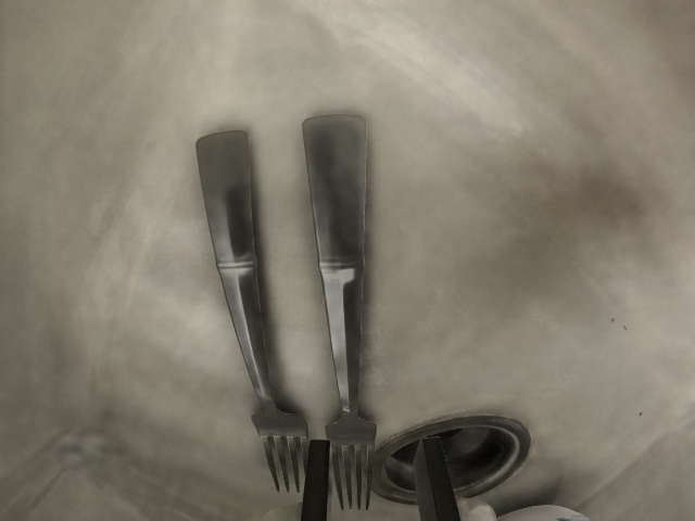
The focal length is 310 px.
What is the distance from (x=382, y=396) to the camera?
0.136 m

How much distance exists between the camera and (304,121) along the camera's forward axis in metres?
0.094

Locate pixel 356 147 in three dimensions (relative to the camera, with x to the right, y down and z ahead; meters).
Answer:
(0.003, -0.037, 0.096)

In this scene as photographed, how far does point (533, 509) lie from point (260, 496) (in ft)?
0.703

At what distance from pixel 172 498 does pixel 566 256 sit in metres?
0.309

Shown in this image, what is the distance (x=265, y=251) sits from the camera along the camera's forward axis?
0.112 metres

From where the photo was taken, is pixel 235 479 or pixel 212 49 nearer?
pixel 212 49

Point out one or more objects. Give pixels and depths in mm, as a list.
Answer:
- large fork [340,227]: 103 mm
- small fork [234,205]: 101 mm

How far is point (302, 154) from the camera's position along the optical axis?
0.329 ft

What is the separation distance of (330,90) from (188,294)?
0.097 metres

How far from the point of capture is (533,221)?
106 mm

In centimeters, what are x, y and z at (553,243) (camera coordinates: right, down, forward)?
(8.5, -0.7, 10.8)

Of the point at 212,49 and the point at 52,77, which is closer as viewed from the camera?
the point at 52,77

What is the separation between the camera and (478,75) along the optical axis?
0.261 feet

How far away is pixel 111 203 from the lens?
0.097m

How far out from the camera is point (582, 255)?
108mm

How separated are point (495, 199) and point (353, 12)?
8.1cm

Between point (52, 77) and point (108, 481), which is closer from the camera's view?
point (52, 77)
